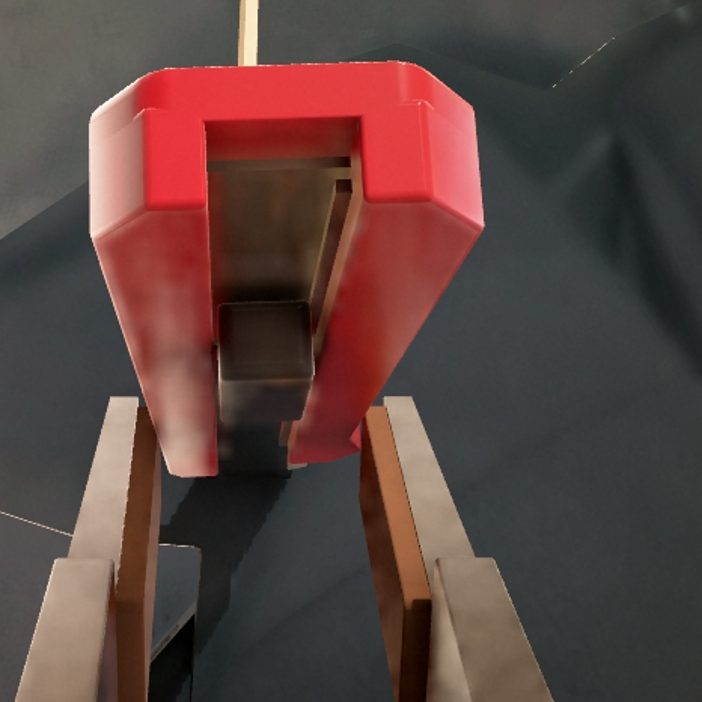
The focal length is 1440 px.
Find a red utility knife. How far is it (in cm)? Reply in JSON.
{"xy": [309, 180], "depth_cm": 10.7}
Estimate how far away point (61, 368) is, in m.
0.242
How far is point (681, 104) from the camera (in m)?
0.336
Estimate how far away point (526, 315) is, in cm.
29.7
